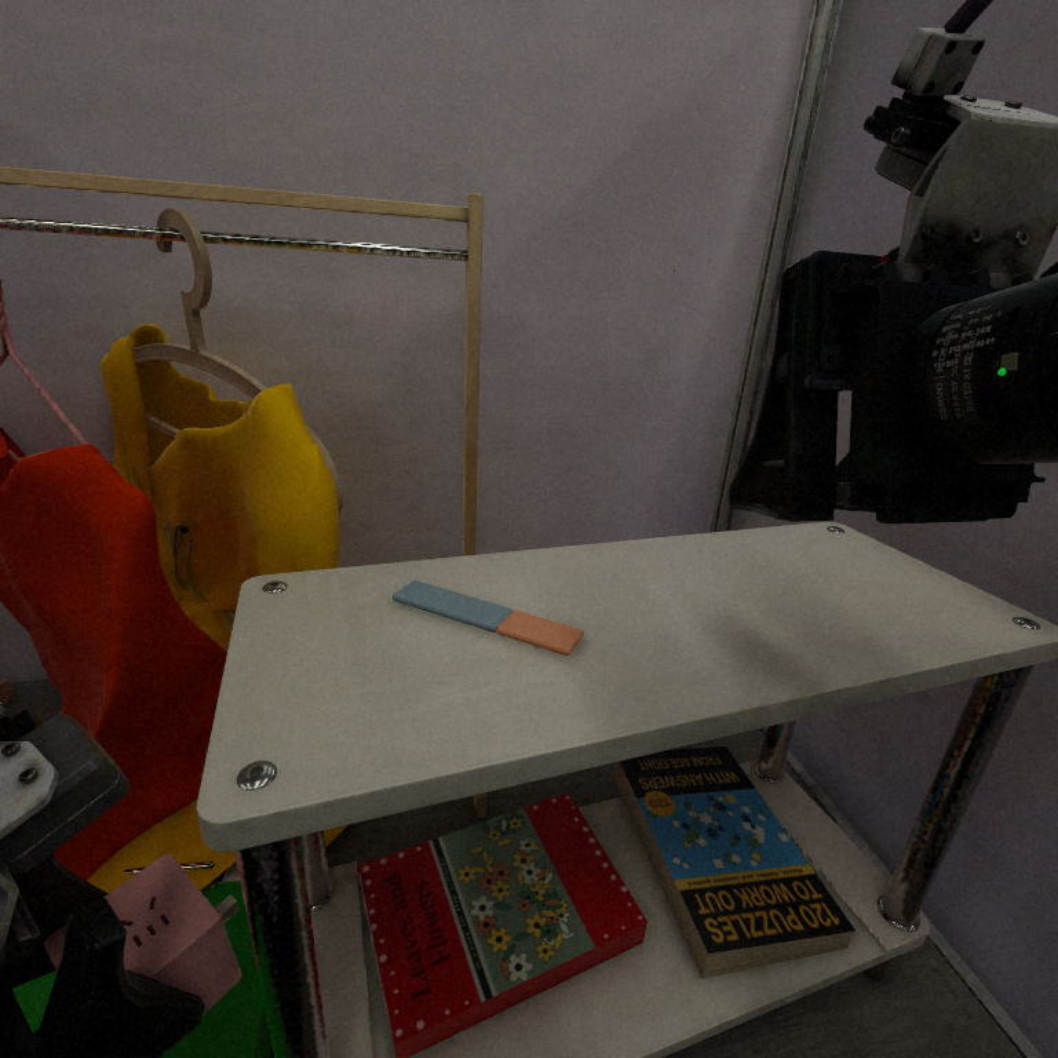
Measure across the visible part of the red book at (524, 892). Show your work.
Actual size ≈ 19.6 cm
Opposite edges: (376, 965), (605, 854)
Size in the image = √((605 - 376)² + (965 - 854)²) = 254 px
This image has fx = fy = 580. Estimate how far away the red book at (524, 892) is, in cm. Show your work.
Depth = focal length × actual size / size in the image = 580 × 19.6 / 254 = 44.8 cm
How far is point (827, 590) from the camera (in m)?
0.411
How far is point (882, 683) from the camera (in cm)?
31.8
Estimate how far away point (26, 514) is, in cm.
44.8
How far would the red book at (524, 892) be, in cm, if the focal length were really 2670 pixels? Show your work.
Depth = focal length × actual size / size in the image = 2670 × 19.6 / 254 = 206.0 cm
